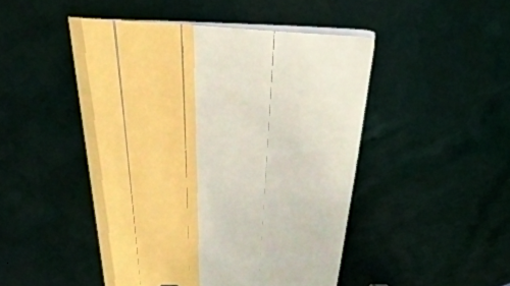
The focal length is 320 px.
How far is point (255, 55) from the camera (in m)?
0.157
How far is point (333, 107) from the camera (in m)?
0.167
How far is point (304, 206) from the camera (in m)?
0.187
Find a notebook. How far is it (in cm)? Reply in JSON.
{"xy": [237, 109], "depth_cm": 16.8}
